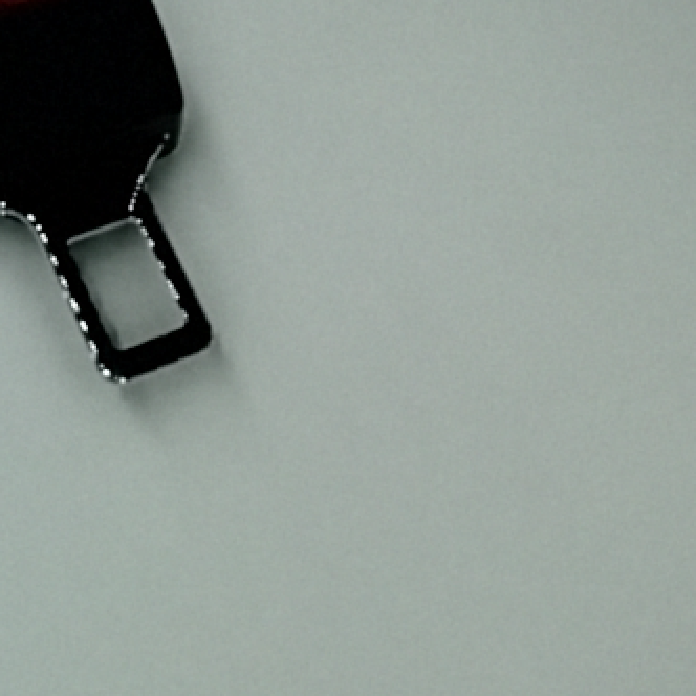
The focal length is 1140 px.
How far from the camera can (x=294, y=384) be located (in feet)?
0.700

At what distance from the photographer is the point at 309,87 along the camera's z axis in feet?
0.774

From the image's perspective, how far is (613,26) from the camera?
0.259m

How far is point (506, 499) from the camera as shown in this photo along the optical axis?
0.215 m

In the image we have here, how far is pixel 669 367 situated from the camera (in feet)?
0.762

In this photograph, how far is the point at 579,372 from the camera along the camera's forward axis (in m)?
0.228

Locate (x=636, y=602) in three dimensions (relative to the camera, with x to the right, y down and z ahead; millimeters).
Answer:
(53, 47, 214)

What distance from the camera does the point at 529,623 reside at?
0.208 metres

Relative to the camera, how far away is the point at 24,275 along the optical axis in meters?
0.209

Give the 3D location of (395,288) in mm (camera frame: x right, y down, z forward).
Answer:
(9, -12, 225)

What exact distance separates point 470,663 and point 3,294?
0.350 ft

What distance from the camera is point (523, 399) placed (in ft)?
0.731

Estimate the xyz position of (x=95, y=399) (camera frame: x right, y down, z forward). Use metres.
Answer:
(-0.045, 0.009, 0.204)
